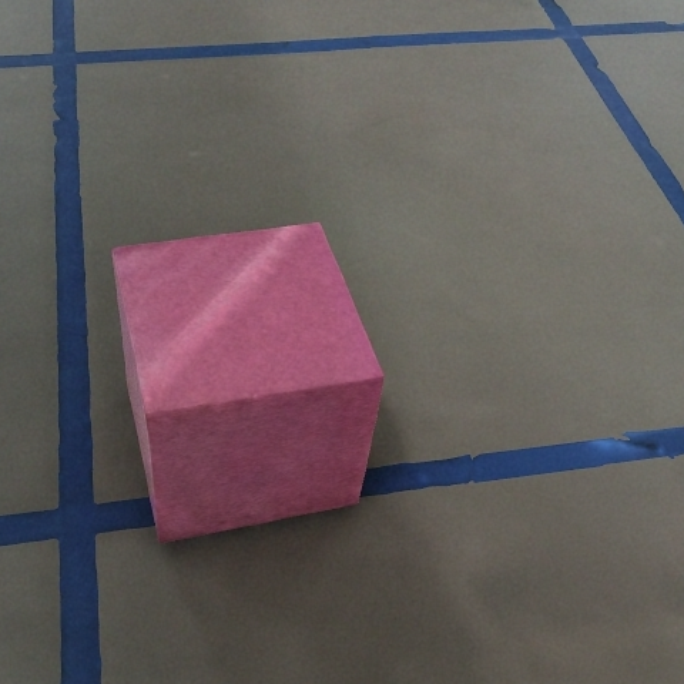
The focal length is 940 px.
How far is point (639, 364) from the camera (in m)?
0.320
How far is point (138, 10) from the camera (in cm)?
45.1
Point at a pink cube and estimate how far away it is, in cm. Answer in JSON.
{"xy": [227, 408], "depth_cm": 22.6}
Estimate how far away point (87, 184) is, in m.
0.365
